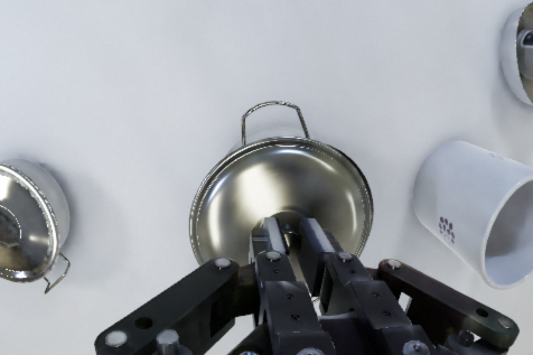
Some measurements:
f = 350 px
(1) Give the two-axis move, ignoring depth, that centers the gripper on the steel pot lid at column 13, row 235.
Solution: left: 7.4 inches, down: 1.2 inches
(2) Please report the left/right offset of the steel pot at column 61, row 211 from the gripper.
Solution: left: 6.0 inches
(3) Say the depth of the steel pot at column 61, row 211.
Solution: 9.5 inches
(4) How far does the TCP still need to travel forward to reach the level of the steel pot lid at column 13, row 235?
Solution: 2.1 inches
